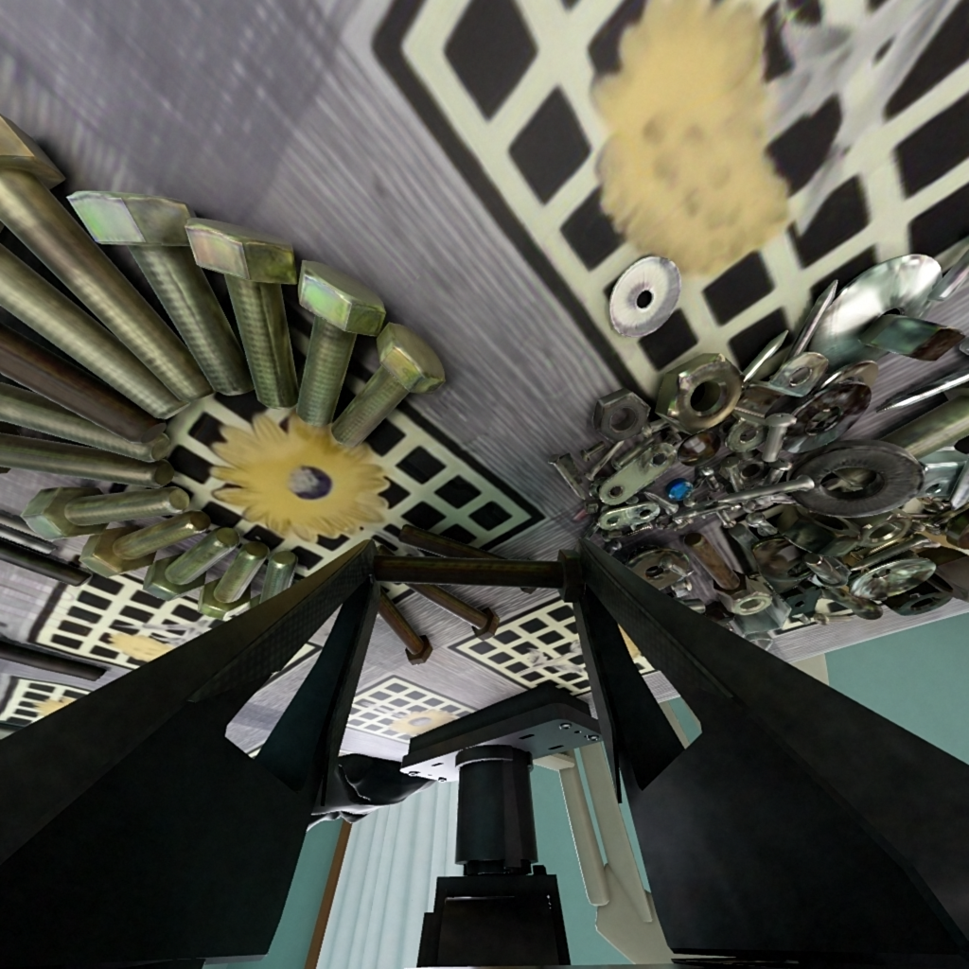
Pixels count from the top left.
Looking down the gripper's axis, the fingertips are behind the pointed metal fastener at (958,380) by 2 cm.
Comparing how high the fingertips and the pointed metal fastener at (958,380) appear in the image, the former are lower.
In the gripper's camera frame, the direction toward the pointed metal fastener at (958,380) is up.
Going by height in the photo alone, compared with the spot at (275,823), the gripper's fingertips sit higher.
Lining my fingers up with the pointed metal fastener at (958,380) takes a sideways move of 16 cm right.
